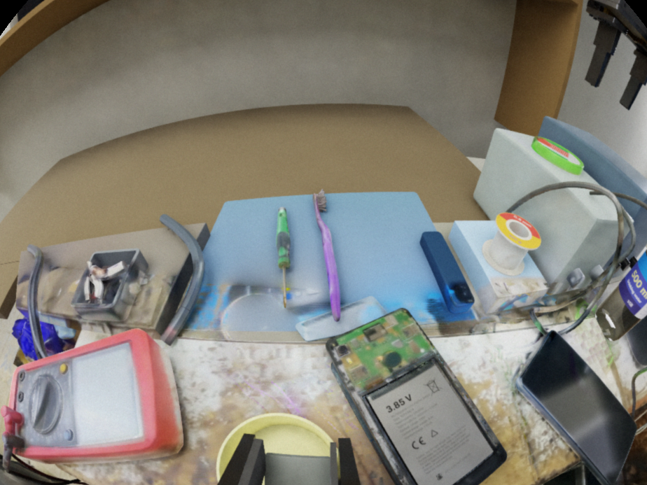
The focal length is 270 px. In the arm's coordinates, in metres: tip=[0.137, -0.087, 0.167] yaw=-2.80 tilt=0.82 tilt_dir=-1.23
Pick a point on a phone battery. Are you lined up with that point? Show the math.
Phone battery: pixel (408, 406)
Where the gripper would land if lowered vertically: (308, 459)
Gap right in the image ≈ 0.065 m
Gap up in the image ≈ 0.034 m
Image right, in the arm's axes = (cos(yaw), sin(yaw)) = (cos(-2.80), sin(-2.80)) = (-0.942, -0.335)
Image up, in the arm's axes = (-sin(yaw), cos(yaw)) = (0.335, -0.942)
Move = gap right * image right + gap up * image up = 0.065 * (-0.942, -0.335) + 0.034 * (0.335, -0.942) = (-0.050, -0.054) m
Goal = tip + move = (0.137, -0.087) + (-0.050, -0.054) = (0.087, -0.141) m
Distance to move = sqrt((-0.050)^2 + (-0.054)^2) = 0.074 m
Lined up (within 0.02 m)? 0.074 >= 0.02, so no
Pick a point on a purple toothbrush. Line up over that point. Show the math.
Purple toothbrush: pixel (317, 200)
Where the gripper would land if lowered vertically: (308, 459)
Gap right in the image ≈ -0.001 m
Gap up in the image ≈ 0.265 m
Image right, in the arm's axes = (cos(yaw), sin(yaw)) = (cos(-2.80), sin(-2.80)) = (-0.942, -0.335)
Image up, in the arm's axes = (-sin(yaw), cos(yaw)) = (0.335, -0.942)
Move = gap right * image right + gap up * image up = -0.001 * (-0.942, -0.335) + 0.265 * (0.335, -0.942) = (0.090, -0.249) m
Goal = tip + move = (0.137, -0.087) + (0.090, -0.249) = (0.227, -0.336) m
Distance to move = sqrt(0.090^2 + (-0.249)^2) = 0.265 m
Lined up before moving (within 0.02 m)? 0.265 >= 0.02, so no
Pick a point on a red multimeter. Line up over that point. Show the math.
Red multimeter: pixel (83, 424)
Where the gripper would land if lowered vertically: (308, 459)
Gap right in the image ≈ -0.150 m
Gap up in the image ≈ -0.011 m, after correcting for the viewing angle (in raw pixels, the point is above the landing spot)
Image right, in the arm's axes = (cos(yaw), sin(yaw)) = (cos(-2.80), sin(-2.80)) = (-0.942, -0.335)
Image up, in the arm's axes = (-sin(yaw), cos(yaw)) = (0.335, -0.942)
Move = gap right * image right + gap up * image up = -0.150 * (-0.942, -0.335) + (-0.011) * (0.335, -0.942) = (0.138, 0.061) m
Goal = tip + move = (0.137, -0.087) + (0.138, 0.061) = (0.275, -0.026) m
Distance to move = sqrt(0.138^2 + 0.061^2) = 0.151 m
Lined up before moving (within 0.02 m)? 0.151 >= 0.02, so no
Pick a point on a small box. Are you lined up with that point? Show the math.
Small box: pixel (461, 239)
Where the gripper would land if lowered vertically: (308, 459)
Gap right in the image ≈ 0.150 m
Gap up in the image ≈ 0.192 m
Image right, in the arm's axes = (cos(yaw), sin(yaw)) = (cos(-2.80), sin(-2.80)) = (-0.942, -0.335)
Image up, in the arm's axes = (-sin(yaw), cos(yaw)) = (0.335, -0.942)
Move = gap right * image right + gap up * image up = 0.150 * (-0.942, -0.335) + 0.192 * (0.335, -0.942) = (-0.077, -0.231) m
Goal = tip + move = (0.137, -0.087) + (-0.077, -0.231) = (0.060, -0.318) m
Distance to move = sqrt((-0.077)^2 + (-0.231)^2) = 0.243 m
Lined up (within 0.02 m)? 0.243 >= 0.02, so no
